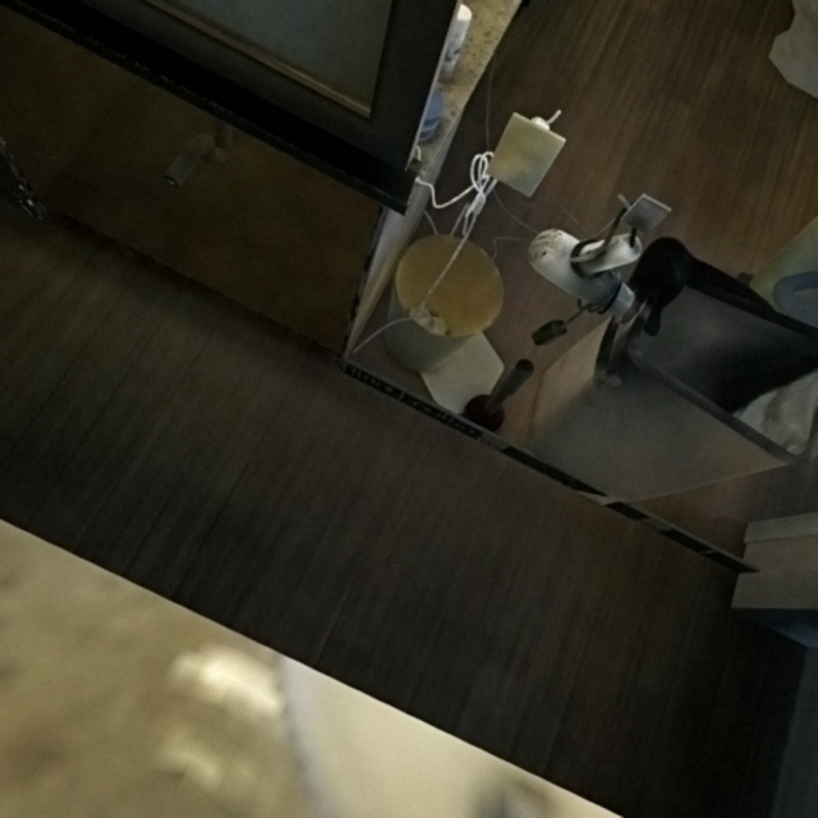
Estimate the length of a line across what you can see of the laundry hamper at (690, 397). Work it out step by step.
True size: about 60.6 cm
Edges: (625, 502), (757, 292)
Size in the image = sqrt((757 - 625)^2 + (502 - 292)^2) = 248 px
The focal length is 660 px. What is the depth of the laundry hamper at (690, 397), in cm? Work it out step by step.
Depth = focal length * true size / size in the image = 660 * 60.6 / 248 = 161.3 cm
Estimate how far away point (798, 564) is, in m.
1.660
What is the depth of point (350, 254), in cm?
175.9
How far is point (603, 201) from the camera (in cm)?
212.4
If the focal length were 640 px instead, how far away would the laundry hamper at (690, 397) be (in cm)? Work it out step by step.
Depth = focal length * true size / size in the image = 640 * 60.6 / 248 = 156.4 cm
